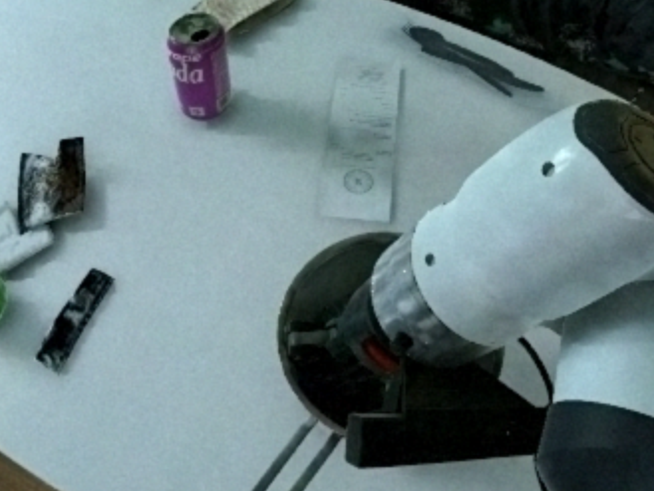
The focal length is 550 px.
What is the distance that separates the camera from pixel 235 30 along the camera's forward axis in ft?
2.317

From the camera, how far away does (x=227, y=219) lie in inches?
22.66

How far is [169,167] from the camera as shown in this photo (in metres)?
0.608

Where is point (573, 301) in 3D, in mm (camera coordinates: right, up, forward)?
(110, -24, 225)

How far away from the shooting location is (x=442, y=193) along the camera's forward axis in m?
0.597

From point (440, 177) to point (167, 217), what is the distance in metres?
0.304

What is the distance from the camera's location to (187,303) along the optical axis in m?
0.529

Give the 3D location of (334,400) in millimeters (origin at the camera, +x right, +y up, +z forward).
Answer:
(5, -139, 480)

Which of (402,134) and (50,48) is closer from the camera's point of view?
(402,134)

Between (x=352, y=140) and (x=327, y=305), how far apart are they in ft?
0.718

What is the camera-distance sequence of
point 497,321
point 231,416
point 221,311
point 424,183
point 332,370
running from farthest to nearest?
point 424,183 → point 221,311 → point 231,416 → point 332,370 → point 497,321

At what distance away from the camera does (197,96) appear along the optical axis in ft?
1.962

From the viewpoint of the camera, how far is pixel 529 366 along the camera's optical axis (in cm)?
50.0

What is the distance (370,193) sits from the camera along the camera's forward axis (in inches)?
23.31

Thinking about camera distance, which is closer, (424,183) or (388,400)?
(388,400)

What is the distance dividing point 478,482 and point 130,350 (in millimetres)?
351

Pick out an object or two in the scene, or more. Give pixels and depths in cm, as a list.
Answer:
- saucepan (340,275): 47.7 cm
- purple soda can (203,82): 58.1 cm
- white paper (348,183): 59.8 cm

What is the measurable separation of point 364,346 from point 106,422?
286 millimetres
